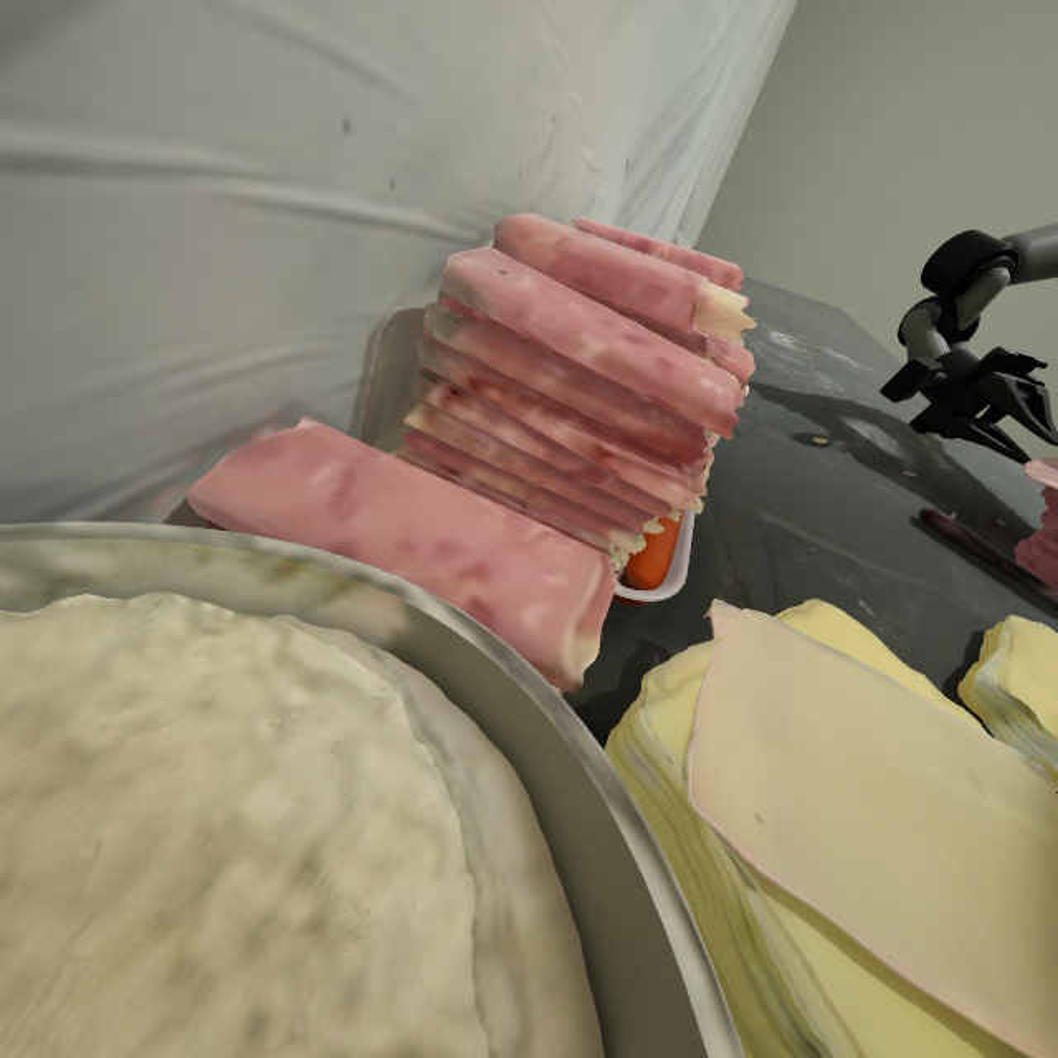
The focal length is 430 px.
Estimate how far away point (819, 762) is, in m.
0.149
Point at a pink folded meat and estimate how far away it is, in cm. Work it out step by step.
Position in the image: (622, 266)
Edge pixels: (496, 223), (753, 328)
Apparent size = √((753 − 496)² + (328 − 223)²) = 278 px
Physical size ≈ 12.9 cm
Distance from the camera = focal length × physical size ÷ apparent size = 430 × 12.9 ÷ 278 = 20.0 cm
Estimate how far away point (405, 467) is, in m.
0.151
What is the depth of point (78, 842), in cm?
6.3
